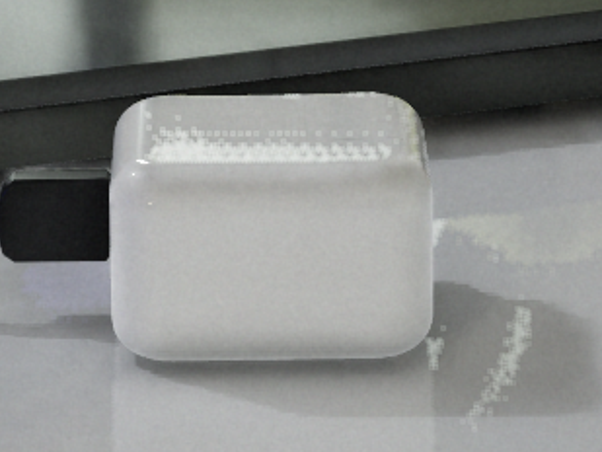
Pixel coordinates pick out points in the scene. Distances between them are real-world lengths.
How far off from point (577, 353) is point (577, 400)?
2.0 centimetres

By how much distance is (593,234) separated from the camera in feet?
2.298

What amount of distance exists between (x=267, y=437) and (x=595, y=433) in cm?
4.4

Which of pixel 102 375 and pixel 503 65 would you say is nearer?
pixel 102 375

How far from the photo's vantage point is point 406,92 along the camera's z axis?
0.752 meters

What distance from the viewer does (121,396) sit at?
0.632 metres

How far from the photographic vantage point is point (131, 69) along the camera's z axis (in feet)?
2.411

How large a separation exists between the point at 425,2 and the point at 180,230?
0.142 metres

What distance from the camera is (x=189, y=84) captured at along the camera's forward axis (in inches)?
29.09

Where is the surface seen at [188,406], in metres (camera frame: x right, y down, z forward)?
(-0.015, 0.025, 0.628)

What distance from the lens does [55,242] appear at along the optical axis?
664 mm

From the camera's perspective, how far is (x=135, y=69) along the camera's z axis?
735 mm

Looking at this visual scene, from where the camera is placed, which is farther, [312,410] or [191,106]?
[191,106]

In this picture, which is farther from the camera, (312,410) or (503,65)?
(503,65)

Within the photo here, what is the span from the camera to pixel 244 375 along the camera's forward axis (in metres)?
0.640

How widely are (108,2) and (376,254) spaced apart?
14.8cm

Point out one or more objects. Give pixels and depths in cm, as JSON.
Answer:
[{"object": "white charger", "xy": [199, 263], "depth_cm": 63.7}]

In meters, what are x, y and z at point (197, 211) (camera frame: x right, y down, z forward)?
(-0.014, -0.002, 0.635)
